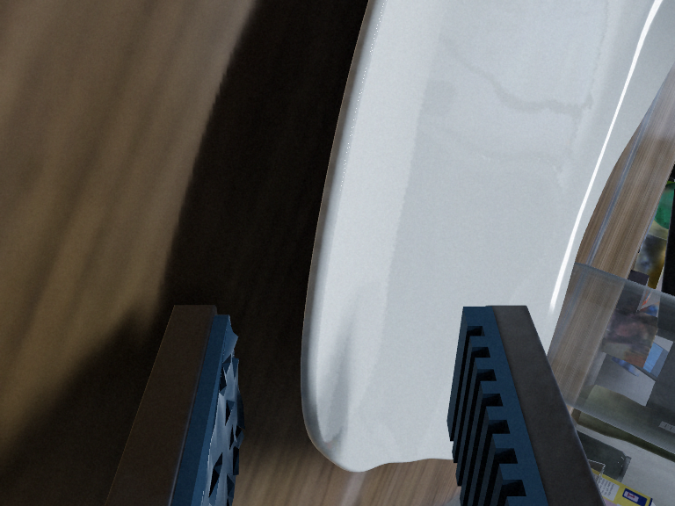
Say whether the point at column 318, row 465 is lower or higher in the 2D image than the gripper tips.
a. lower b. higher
a
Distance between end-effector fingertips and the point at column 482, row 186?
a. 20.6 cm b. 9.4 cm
b
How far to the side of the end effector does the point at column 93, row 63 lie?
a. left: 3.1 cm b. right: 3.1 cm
a
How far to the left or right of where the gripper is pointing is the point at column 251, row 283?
left: 1.7 cm
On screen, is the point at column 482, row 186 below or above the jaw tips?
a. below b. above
b
